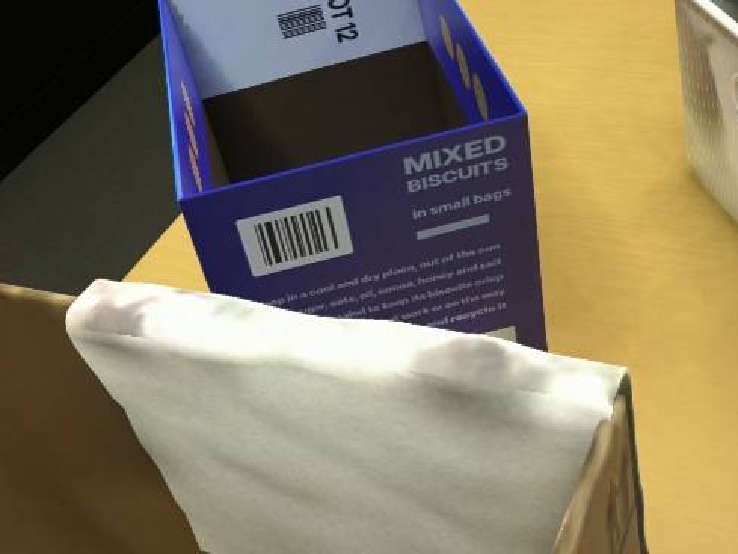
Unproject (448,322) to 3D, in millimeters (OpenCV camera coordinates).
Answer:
(41, 23, 552)

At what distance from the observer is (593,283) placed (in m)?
0.72

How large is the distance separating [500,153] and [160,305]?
18.6 cm

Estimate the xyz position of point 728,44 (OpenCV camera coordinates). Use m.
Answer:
(0.209, -0.135, 0.636)

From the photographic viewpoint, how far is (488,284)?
539 mm

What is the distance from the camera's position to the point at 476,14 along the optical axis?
101.9cm

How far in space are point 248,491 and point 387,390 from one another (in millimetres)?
106

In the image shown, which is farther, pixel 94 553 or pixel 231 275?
pixel 94 553

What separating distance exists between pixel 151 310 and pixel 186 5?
1.176 feet

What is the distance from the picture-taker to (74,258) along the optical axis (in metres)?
2.16

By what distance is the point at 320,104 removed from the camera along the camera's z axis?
2.390 feet

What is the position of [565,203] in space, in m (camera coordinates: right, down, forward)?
(0.142, -0.054, 0.787)

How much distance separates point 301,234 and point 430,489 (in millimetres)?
179

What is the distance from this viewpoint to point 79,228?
2240mm

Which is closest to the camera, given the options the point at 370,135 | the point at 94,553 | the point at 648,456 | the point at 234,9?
the point at 94,553

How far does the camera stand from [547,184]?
31.75 inches

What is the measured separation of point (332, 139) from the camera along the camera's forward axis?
747 millimetres

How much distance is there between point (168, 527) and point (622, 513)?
24.3 cm

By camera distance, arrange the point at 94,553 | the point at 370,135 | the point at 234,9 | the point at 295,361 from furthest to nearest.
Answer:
the point at 370,135 → the point at 234,9 → the point at 94,553 → the point at 295,361

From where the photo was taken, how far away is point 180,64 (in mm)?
645

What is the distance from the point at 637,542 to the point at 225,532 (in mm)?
170

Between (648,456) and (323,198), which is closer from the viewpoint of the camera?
(323,198)

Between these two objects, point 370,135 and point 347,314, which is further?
point 370,135
